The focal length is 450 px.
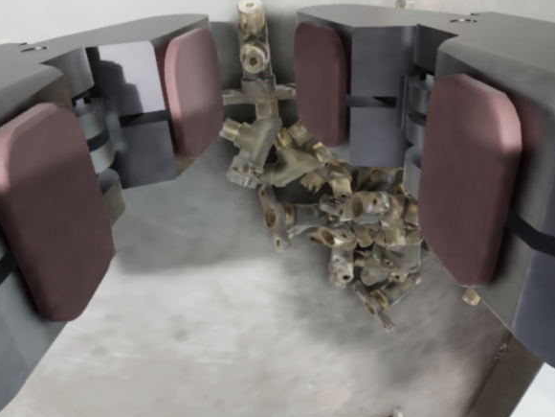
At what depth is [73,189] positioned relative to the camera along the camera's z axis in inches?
2.67

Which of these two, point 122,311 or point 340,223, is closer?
point 340,223

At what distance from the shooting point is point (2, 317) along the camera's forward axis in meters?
0.055

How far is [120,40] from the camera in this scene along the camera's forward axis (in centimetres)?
9.9

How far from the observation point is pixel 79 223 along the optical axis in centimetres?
6.9

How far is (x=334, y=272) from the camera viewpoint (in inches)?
10.71

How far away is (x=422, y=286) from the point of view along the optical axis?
314mm

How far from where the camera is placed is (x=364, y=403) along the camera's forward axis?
37.2 centimetres

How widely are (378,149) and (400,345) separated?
271 millimetres

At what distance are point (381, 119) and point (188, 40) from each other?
0.164 ft

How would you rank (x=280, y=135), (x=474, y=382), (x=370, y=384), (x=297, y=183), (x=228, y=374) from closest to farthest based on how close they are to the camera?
(x=280, y=135)
(x=297, y=183)
(x=228, y=374)
(x=370, y=384)
(x=474, y=382)

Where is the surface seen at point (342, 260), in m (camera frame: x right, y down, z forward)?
(0.037, 0.030, 0.260)

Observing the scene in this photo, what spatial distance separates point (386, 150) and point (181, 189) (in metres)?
0.143

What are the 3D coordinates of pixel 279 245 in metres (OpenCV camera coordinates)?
(0.001, 0.019, 0.224)

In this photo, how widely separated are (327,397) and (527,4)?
0.296 meters

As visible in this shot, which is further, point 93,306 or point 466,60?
point 93,306

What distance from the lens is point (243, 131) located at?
209 mm
